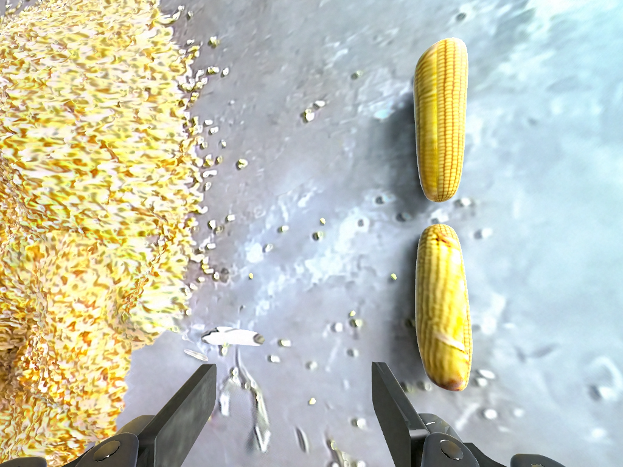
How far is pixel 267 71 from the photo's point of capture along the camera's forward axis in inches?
13.07

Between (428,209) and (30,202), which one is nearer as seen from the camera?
(428,209)

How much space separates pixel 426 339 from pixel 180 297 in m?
0.37

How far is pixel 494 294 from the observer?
26.2 centimetres

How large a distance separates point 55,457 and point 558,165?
88.8cm

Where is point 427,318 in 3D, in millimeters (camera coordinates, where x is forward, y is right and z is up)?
(232, 137, -100)

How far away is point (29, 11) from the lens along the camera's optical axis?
0.44 metres

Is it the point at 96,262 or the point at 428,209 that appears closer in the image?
the point at 428,209

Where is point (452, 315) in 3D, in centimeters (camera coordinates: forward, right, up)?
(21.8, 15.7, -9.2)

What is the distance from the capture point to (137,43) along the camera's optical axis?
0.35 meters

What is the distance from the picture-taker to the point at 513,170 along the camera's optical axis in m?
0.26

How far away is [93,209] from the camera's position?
0.33 m

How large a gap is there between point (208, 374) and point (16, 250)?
19.91 inches

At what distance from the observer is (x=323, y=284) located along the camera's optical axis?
296 millimetres

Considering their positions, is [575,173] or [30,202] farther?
[30,202]

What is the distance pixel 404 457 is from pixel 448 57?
0.34 metres

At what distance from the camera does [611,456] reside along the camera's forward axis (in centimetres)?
23.2

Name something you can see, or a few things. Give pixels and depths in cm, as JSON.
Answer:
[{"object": "corn ear", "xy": [441, 76], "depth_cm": 22.9}, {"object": "white husk scrap", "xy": [215, 335], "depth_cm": 31.8}]
